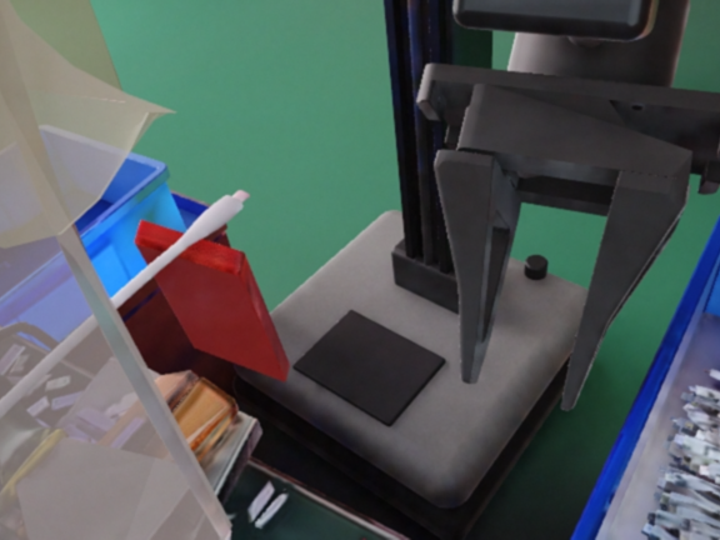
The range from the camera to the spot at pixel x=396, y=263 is 115.8 centimeters.
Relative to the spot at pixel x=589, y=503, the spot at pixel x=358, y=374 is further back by 60.6 centimeters.
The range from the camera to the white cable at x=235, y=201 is 32.5 centimeters.
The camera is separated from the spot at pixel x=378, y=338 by 111.0 centimeters.
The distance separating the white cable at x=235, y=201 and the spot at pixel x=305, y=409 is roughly 78.2 centimeters.
